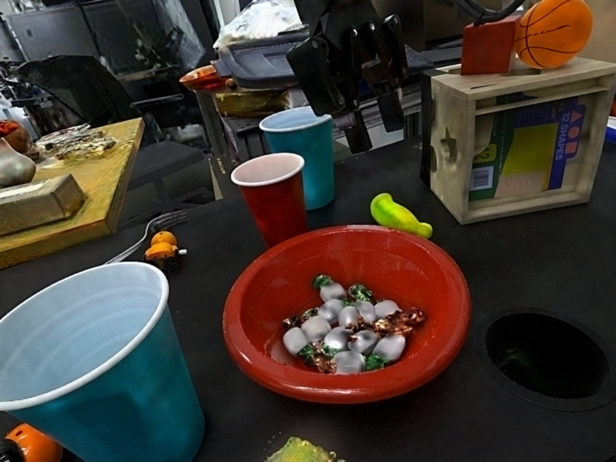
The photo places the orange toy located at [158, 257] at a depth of 0.42 meters.
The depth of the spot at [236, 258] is 0.42 meters.
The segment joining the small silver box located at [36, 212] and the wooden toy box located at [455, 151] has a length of 0.57 meters.
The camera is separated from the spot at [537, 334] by 0.29 meters.
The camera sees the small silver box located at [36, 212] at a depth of 0.52 meters.
